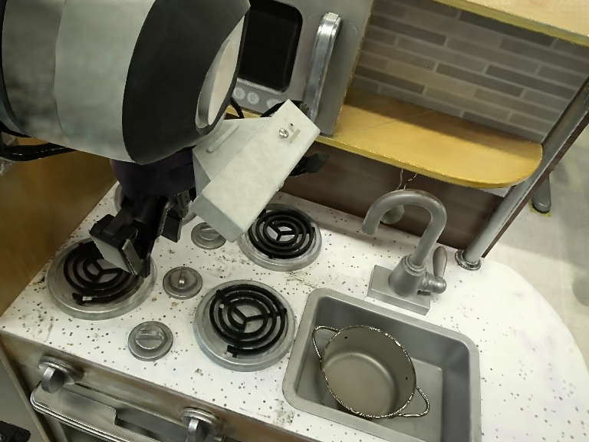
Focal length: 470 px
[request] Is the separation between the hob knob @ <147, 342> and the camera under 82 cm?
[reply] yes
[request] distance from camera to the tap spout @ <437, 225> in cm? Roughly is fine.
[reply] 60 cm
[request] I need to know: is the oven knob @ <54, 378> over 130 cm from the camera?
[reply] no
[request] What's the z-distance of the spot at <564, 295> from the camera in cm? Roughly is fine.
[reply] 158 cm
